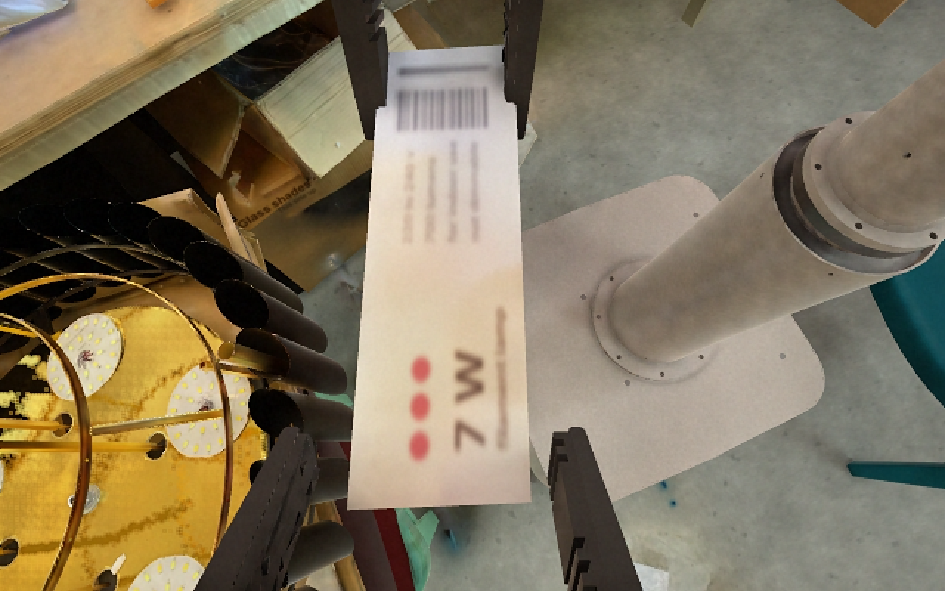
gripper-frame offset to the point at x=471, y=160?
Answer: Right: 0.9 cm, up: 5.5 cm and forward: 4.9 cm
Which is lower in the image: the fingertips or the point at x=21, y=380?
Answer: The fingertips
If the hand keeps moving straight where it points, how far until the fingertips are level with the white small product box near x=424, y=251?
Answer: Around 3.0 cm
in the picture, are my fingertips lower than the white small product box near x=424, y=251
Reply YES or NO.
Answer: YES
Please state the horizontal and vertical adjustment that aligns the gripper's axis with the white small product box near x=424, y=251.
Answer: Left: 0.3 cm and up: 3.8 cm
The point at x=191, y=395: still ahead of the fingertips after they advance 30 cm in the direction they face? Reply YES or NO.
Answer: NO
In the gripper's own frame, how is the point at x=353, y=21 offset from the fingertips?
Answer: Left: 2.0 cm, up: 8.7 cm and forward: 5.7 cm
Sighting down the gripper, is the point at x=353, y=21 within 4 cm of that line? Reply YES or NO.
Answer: NO
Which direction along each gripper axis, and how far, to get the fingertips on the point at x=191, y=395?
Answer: Left: 24.6 cm, down: 20.1 cm and forward: 23.0 cm
